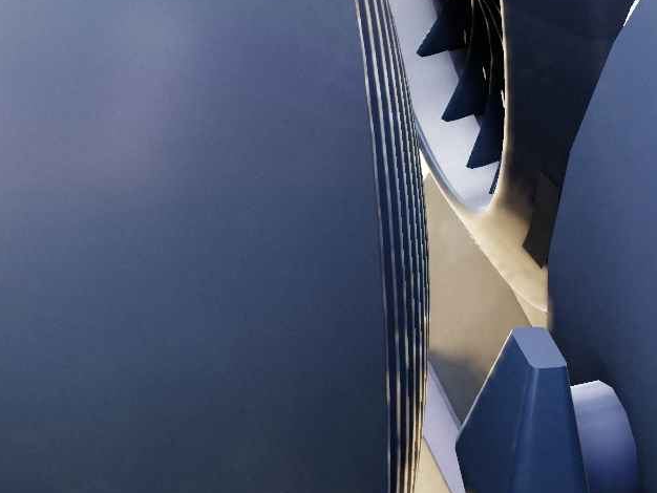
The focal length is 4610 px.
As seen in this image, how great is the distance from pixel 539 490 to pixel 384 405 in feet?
0.08

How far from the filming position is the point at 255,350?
581 millimetres

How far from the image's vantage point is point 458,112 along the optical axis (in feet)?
2.66

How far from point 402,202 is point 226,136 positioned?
0.130 ft

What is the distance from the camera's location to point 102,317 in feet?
1.88

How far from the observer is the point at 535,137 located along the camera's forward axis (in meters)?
0.72

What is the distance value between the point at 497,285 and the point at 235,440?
290mm

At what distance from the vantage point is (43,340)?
0.57 meters

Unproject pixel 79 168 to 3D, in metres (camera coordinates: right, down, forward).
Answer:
(-0.031, -0.010, 0.572)

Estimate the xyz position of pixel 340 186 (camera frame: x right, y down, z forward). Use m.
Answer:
(0.002, -0.008, 0.590)

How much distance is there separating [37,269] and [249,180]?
3.0 centimetres

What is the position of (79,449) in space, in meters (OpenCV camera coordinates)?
(-0.031, 0.025, 0.575)

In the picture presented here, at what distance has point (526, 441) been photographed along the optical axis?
587 mm

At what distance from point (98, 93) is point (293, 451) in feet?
0.17

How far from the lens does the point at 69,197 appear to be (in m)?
0.57

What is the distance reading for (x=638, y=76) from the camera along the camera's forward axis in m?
0.59

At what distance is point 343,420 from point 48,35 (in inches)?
2.51

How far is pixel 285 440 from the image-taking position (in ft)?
1.93
